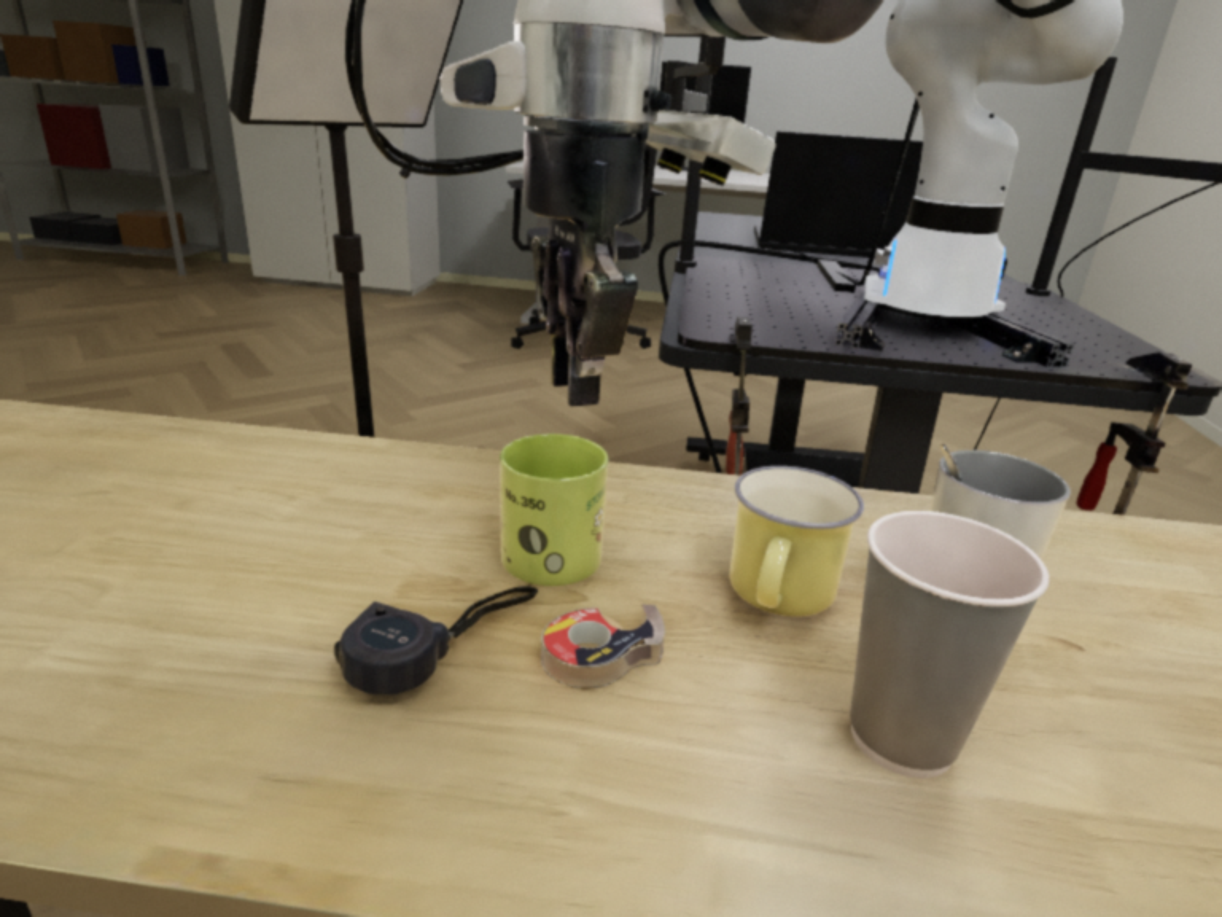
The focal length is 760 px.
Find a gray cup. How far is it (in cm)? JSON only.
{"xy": [920, 642], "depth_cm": 39.6}
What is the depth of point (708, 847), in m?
0.393
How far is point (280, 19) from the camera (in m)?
0.658
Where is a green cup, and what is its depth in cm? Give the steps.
Pixel: (565, 475)
Edge pixels: (553, 435), (553, 585)
Apparent size = 585 - 435 = 150 px
True size: about 12.5 cm
Depth = focal length * true size / apparent size = 760 * 12.5 / 150 = 63.3 cm
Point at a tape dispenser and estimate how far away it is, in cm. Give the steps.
Pixel: (607, 661)
Edge pixels: (541, 652), (663, 642)
Apparent size = sqrt((663 - 541)^2 + (652 - 642)^2) = 122 px
True size: about 8.3 cm
Depth = focal length * true size / apparent size = 760 * 8.3 / 122 = 51.7 cm
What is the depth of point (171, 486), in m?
0.705
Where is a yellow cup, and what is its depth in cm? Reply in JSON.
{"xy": [793, 537], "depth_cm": 54.3}
